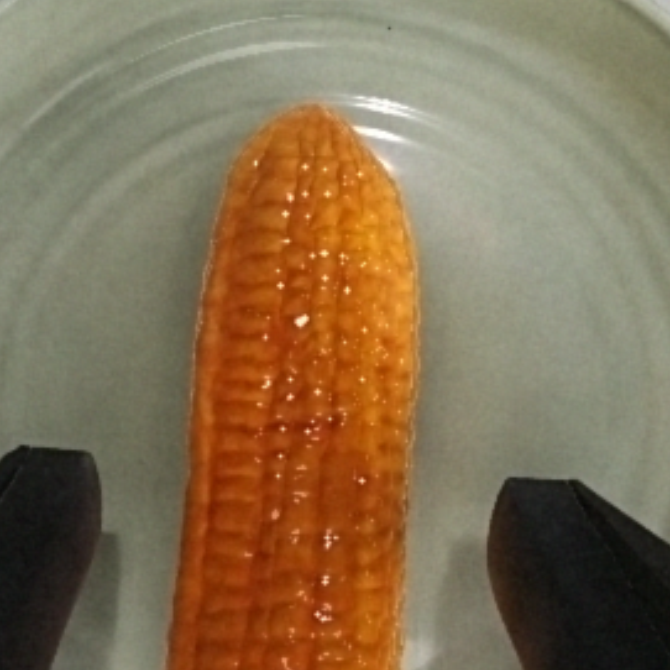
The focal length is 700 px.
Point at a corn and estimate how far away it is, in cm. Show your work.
Pixel: (339, 424)
Opposite edges: (185, 500), (410, 510)
Apparent span = sqrt((410 - 185)^2 + (510 - 500)^2) = 225 px
True span ≈ 3.7 cm
Depth = focal length * true span / apparent span = 700 * 3.7 / 225 = 11.5 cm
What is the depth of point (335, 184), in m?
0.117
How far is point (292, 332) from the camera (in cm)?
11.2
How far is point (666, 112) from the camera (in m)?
0.137
